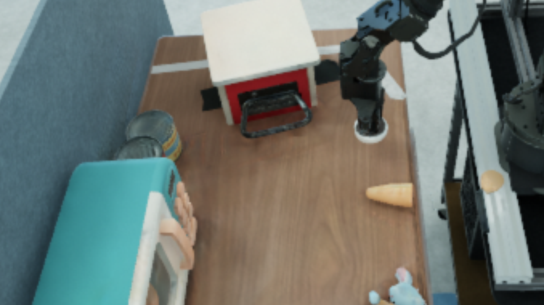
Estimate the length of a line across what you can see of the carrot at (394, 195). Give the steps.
Real size ≈ 6.0 cm
Endpoints: (365, 195), (412, 195)
Size in the image = 412 − 365 = 47 px
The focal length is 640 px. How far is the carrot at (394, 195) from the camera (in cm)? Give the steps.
Depth = focal length × real size ÷ size in the image = 640 × 6.0 ÷ 47 = 81.7 cm
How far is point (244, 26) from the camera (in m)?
0.914
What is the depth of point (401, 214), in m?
0.811
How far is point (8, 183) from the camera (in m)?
0.605
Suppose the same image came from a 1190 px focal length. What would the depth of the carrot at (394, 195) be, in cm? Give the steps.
Depth = focal length × real size ÷ size in the image = 1190 × 6.0 ÷ 47 = 151.9 cm
